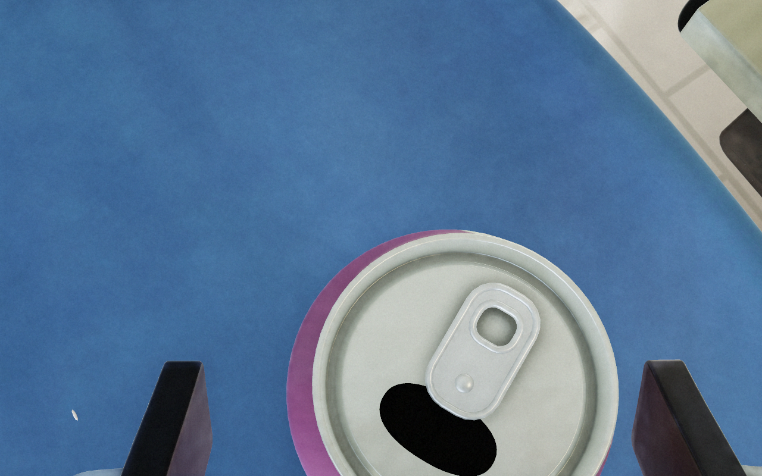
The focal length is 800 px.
(1) Advance the TCP 26cm along its approach direction: would it remain short of pixel (478, 6)?
A. Yes B. No
Solution: B.
(2) Would pixel (98, 312) remain out ahead of the end effector after it moves 10cm forward?
A. No B. Yes
Solution: A.
(3) Pixel (253, 349) closer than 5cm to the fingertips?
A. No B. Yes
Solution: A.
